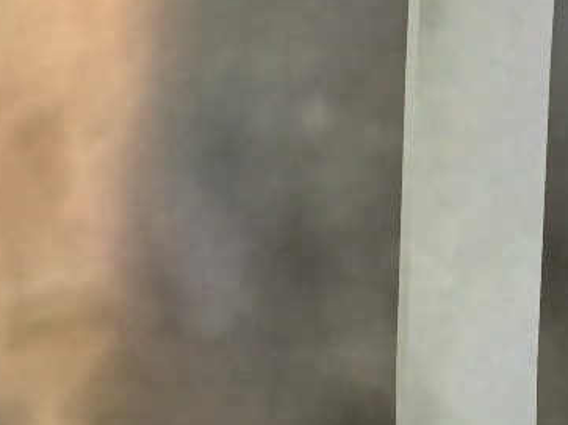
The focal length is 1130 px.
(1) Measure the pale strip seen at (476, 139) to the spot at (437, 214), straight line. Report lengths in cm. Tell me briefly.
Solution: Around 1.7 centimetres, point to point.
(2) Work out how far the spot at (463, 260) is from the camera's viewpoint. Report lengths in cm. Answer in a sentence.
Solution: Its depth is about 22.4 centimetres.
(3) How far off is the spot at (437, 214) from whoever took this picture, in cm? Tell me briefly.
Solution: 22.1 centimetres.
(4) Find the depth of the pale strip seen at (476, 139). Report lengths in cm. Tell me briefly.
Solution: Roughly 22.2 centimetres.
(5) What's the camera's distance to the spot at (451, 239), in cm? Tell me briefly.
Solution: Maybe 22.2 centimetres.
